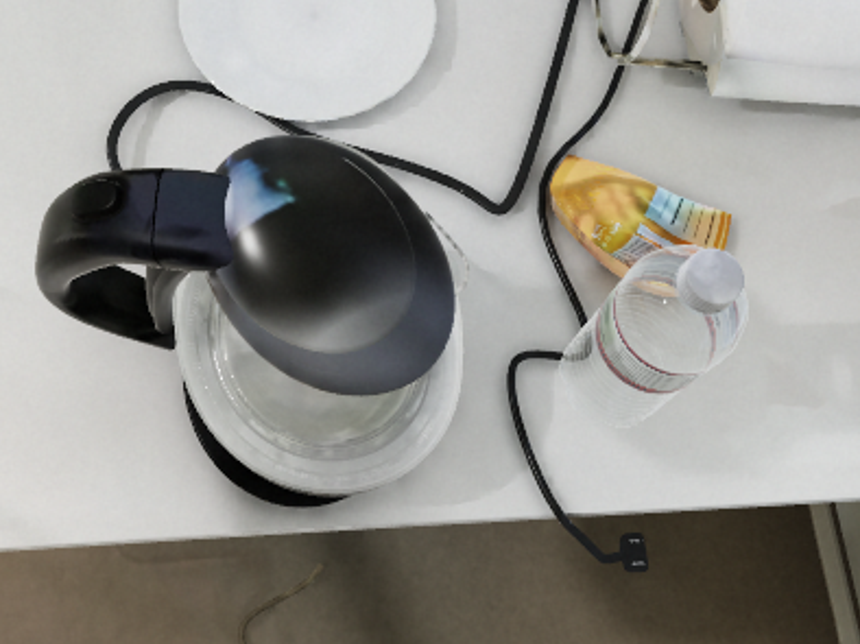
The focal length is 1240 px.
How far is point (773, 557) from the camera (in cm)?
145.4
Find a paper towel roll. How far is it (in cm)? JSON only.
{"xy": [810, 18], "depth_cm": 76.6}
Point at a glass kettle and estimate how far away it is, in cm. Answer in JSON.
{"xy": [317, 256], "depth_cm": 53.6}
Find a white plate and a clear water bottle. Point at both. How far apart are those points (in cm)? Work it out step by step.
White plate: at (315, 42), depth ≈ 82.9 cm
Clear water bottle: at (662, 332), depth ≈ 59.5 cm
Difference in the image plane ≈ 24.0 cm
Depth difference = 82.9 - 59.5 = 23.4 cm
Distance = √(difference in the image plane² + depth difference²) = √(24.0² + 23.4²) = 33.5 cm
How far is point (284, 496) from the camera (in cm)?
68.9
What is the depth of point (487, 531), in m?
1.441
